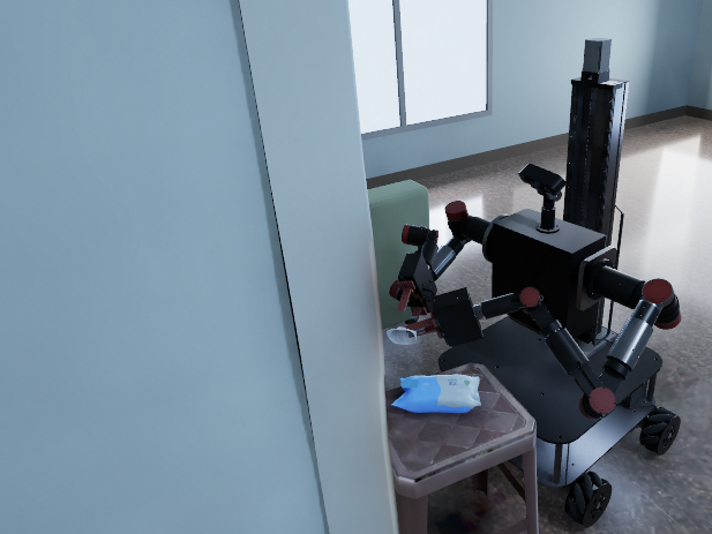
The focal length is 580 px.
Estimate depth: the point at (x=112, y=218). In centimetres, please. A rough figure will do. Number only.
66

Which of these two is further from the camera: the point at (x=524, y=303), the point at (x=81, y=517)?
point at (x=524, y=303)

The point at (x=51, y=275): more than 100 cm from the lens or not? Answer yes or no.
no

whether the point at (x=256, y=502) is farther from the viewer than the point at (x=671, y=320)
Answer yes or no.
no

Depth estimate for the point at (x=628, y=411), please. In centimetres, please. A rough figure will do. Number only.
186

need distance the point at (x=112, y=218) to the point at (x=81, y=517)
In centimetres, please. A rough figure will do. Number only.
40

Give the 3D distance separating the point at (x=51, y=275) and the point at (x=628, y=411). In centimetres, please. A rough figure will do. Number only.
179

